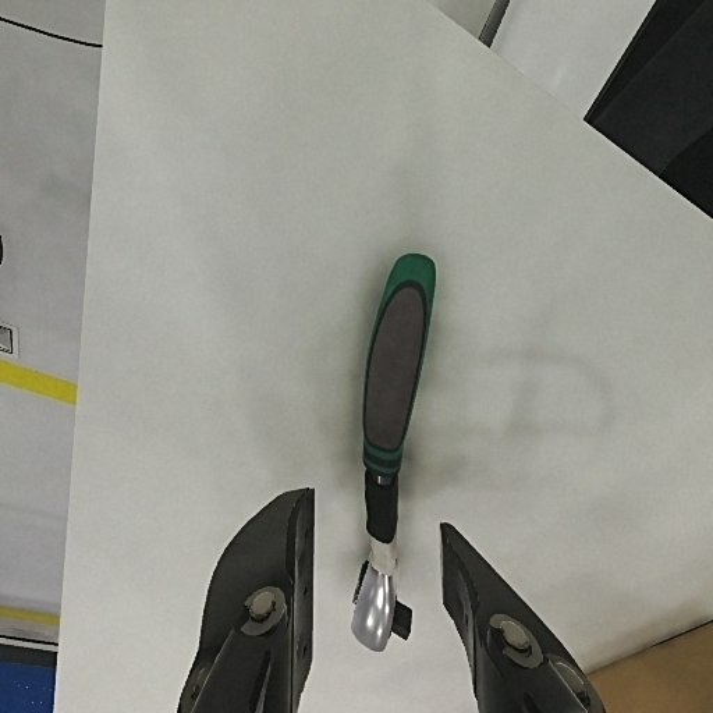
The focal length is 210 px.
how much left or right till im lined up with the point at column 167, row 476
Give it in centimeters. left by 10.8 cm
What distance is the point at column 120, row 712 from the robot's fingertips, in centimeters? 34.5 cm
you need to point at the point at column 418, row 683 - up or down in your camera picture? down
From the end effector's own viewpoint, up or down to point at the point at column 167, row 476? up
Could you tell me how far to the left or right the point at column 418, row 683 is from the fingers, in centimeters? right by 4.9 cm
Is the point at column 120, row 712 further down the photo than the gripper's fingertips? yes
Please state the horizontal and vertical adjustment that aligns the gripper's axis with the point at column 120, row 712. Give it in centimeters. left by 22.4 cm, down by 23.7 cm
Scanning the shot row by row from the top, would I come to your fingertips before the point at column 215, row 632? yes
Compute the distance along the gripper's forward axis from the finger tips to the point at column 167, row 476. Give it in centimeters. 1.3 cm
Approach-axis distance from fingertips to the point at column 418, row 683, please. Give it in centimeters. 11.2 cm
